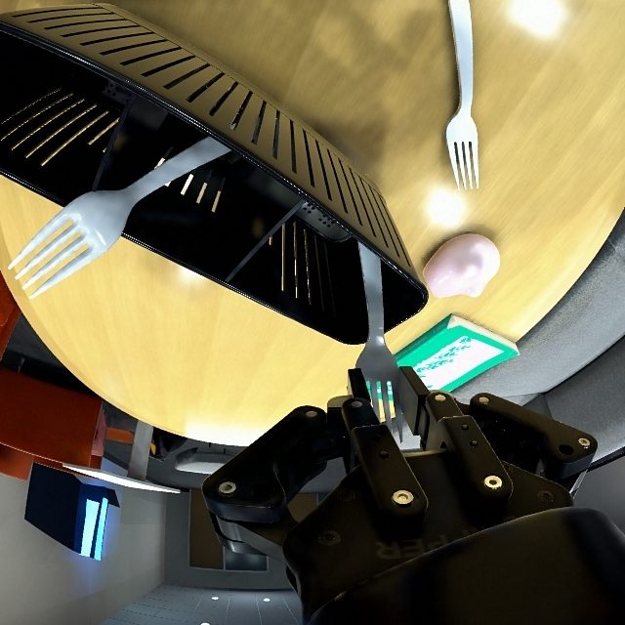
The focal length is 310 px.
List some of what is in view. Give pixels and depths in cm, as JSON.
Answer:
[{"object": "white fork", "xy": [461, 20], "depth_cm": 11.3}, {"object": "black utensil rack", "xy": [270, 191], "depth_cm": 14.2}, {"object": "plastic utensil", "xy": [377, 363], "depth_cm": 17.2}]

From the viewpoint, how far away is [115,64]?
0.066 meters

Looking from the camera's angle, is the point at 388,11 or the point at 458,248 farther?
the point at 458,248

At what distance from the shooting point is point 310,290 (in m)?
0.187

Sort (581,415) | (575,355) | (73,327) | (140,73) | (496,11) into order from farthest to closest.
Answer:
(581,415) > (575,355) > (73,327) > (496,11) > (140,73)

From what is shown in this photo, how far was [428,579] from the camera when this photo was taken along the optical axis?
30 mm

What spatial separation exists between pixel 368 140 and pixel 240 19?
0.390 feet

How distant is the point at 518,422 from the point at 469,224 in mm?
210

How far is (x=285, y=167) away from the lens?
11.1cm

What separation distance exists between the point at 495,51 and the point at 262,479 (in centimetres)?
26.3

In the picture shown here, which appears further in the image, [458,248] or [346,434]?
[458,248]

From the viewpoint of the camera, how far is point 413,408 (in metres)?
0.135

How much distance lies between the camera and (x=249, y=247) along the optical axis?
0.432 feet

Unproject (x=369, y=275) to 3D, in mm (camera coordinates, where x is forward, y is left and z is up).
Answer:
(179, -33, 21)

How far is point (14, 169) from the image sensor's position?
77 mm

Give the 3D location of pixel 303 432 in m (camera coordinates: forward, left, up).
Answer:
(0.104, 0.003, -0.042)

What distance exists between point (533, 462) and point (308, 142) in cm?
19.0

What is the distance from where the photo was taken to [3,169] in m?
0.073
